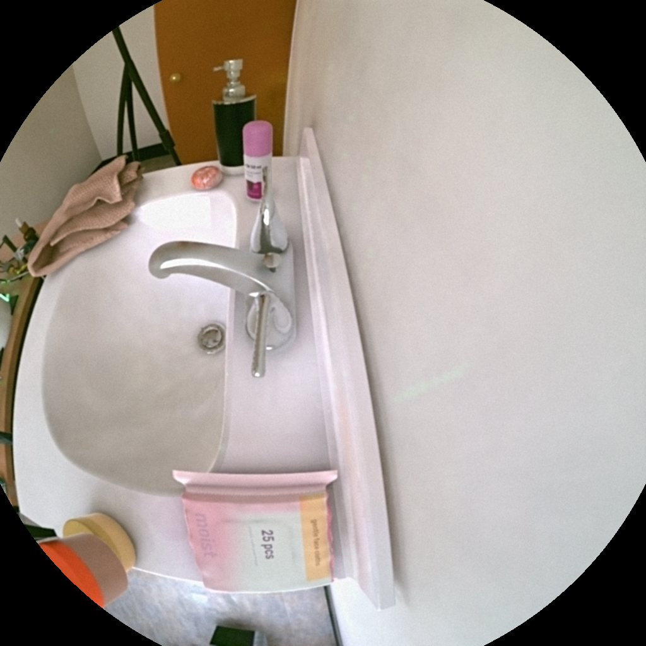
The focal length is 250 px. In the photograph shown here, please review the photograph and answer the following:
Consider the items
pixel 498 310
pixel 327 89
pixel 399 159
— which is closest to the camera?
pixel 498 310

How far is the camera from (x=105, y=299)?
0.946 feet

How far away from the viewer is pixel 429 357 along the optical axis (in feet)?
0.338

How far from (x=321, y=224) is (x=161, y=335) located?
12.07 inches

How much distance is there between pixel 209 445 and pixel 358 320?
21.1 centimetres

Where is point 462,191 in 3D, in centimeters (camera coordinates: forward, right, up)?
(7.0, 4.9, 4.7)

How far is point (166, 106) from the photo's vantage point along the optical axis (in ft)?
2.449

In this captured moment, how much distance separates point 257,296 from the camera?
6.75 inches

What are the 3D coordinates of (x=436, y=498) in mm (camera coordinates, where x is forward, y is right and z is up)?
(89, 54, -83)

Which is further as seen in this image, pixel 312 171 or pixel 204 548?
pixel 312 171

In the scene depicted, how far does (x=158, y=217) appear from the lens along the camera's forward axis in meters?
0.327

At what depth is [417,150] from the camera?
90mm

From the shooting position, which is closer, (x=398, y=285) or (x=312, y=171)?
(x=398, y=285)

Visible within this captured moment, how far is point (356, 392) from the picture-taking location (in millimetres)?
162

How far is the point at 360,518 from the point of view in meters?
0.136

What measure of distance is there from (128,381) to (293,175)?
411 millimetres

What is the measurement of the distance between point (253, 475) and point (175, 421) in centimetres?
17.2

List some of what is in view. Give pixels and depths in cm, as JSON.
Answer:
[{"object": "faucet handle", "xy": [272, 241], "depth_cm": 24.1}, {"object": "pinkish-beige towel", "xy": [83, 230], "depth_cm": 24.3}]
